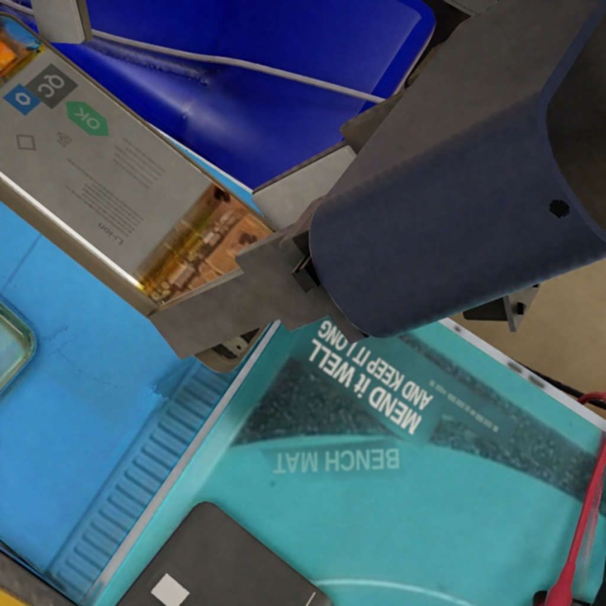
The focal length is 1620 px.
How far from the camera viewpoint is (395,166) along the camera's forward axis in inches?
17.31

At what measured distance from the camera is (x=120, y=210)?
56.0 cm

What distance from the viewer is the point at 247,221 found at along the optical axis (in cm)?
58.9

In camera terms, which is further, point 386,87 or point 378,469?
point 386,87

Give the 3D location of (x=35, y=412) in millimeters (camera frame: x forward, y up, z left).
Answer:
(719, -48, 118)

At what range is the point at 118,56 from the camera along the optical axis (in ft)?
3.324

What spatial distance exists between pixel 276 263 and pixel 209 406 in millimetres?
237

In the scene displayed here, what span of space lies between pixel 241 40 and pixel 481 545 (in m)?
0.420

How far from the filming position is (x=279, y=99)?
1.016 m

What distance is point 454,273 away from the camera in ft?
1.405

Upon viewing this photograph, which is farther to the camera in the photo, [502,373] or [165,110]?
[165,110]

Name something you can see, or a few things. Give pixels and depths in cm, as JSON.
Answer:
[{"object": "light grey cable", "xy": [312, 82], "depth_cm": 98.6}, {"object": "white square", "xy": [168, 592], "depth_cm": 69.9}, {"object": "red lead plug", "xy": [556, 592], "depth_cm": 69.2}]

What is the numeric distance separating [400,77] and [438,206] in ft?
2.033

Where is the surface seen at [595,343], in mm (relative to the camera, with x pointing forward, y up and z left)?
(1475, -37, -265)

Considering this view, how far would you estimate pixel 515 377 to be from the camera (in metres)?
0.734

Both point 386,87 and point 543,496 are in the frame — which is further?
point 386,87

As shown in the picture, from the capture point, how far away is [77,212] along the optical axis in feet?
1.802

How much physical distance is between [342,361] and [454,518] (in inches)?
3.38
